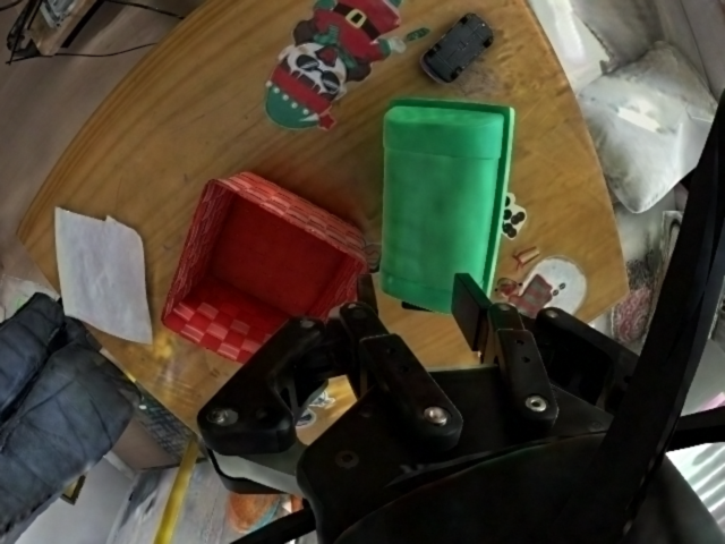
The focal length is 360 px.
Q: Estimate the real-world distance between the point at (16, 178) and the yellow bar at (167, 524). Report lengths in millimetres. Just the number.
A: 1732
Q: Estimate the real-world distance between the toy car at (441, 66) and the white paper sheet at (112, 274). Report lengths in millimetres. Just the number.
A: 382
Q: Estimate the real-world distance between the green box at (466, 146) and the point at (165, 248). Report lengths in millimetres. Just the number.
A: 295
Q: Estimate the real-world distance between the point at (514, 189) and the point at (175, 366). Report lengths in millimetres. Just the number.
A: 425
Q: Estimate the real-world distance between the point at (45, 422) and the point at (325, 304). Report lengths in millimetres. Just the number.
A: 572
